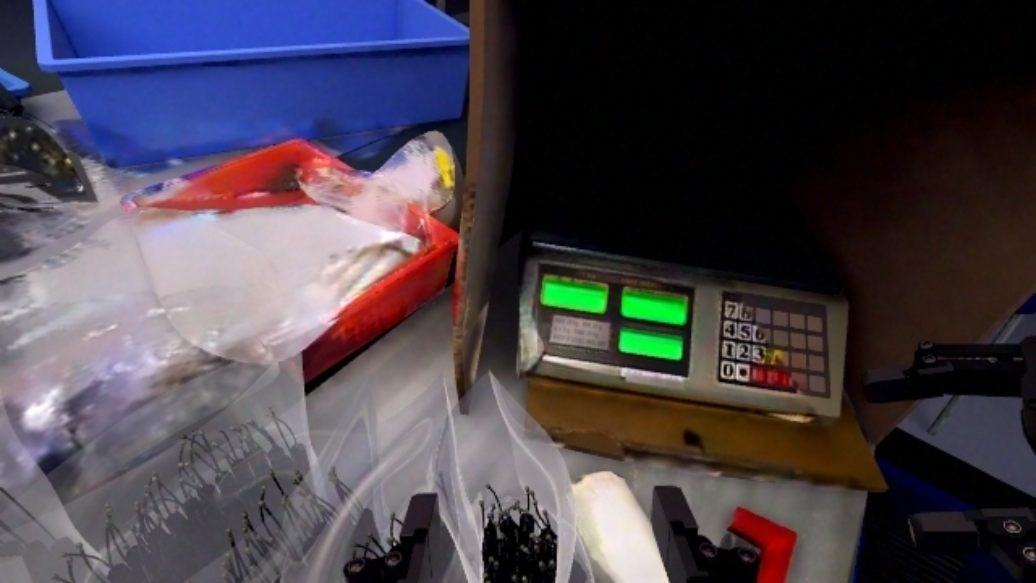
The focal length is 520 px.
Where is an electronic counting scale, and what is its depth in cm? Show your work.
Pixel: (619, 256)
Opposite edges: (518, 259), (848, 308)
Size in pixels = sqrt((848 - 518)^2 + (308 - 259)^2) = 334 px
True size: about 34.3 cm
Distance = focal length * true size / size in pixels = 520 * 34.3 / 334 = 53.4 cm
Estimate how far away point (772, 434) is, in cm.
50.7
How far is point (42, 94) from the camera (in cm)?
85.0
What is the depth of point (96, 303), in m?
0.430
